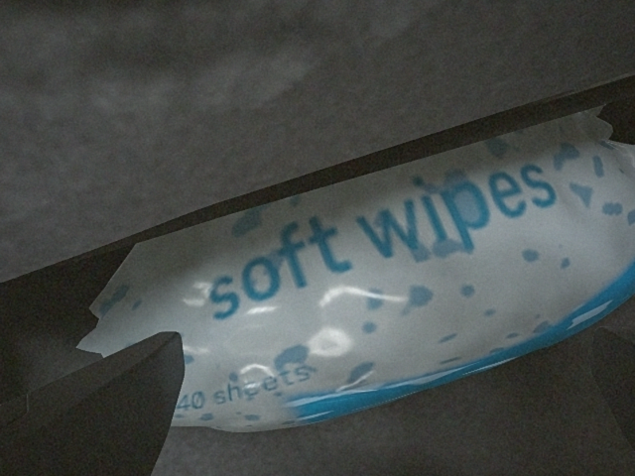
Let me check the distance from the spot at pixel (447, 21) to the spot at pixel (571, 330). Measure in centimetres. Don't use digits. Answer: Thirteen centimetres
Find the distance between the spot at pixel (563, 305) and the camera. Measure in centimetres. Don't use digits. Answer: Seventeen centimetres
How much greater is the camera distance to the spot at pixel (571, 330) than to the spot at pixel (112, 122) in centimetres? Don't use digits. Answer: Nine centimetres
Determine the distance from the spot at pixel (66, 470) to the spot at pixel (563, 305). Measure in centimetres. Don't use digits. Answer: Fifteen centimetres
Where along the depth axis is the spot at pixel (66, 470), counting from the camera in centimetres? Don't use digits. Answer: Seven centimetres
